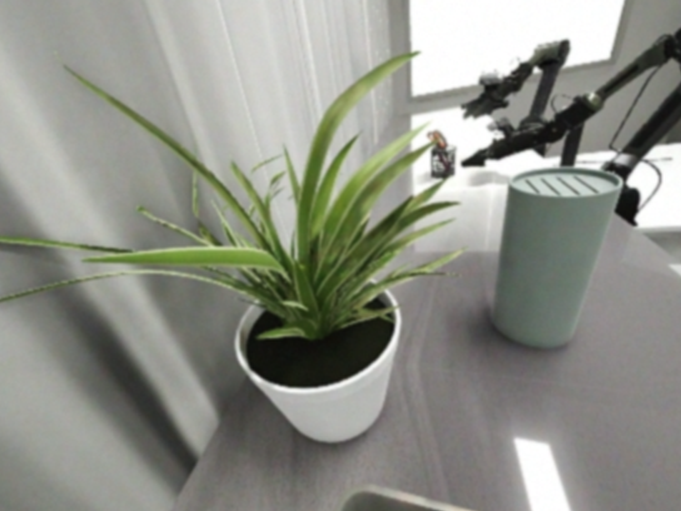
Q1. So how far is the knife block at (536, 247) from the spider plant at (327, 370)? [centimeters]
A1. 28

Q2. What depth does the camera see the black mesh bin at (440, 175) at? [centimeters]
A2. 108

Q3. the camera and the spider plant at (327, 370) more than 20 centimeters apart? (Y/N)
A3. Y.

Q4. Please report the distance between the lens and the knife block at (536, 247). [centimeters]
A4. 36

Q5. camera to pixel (122, 240) distance pls
[centimeters]
A5. 26

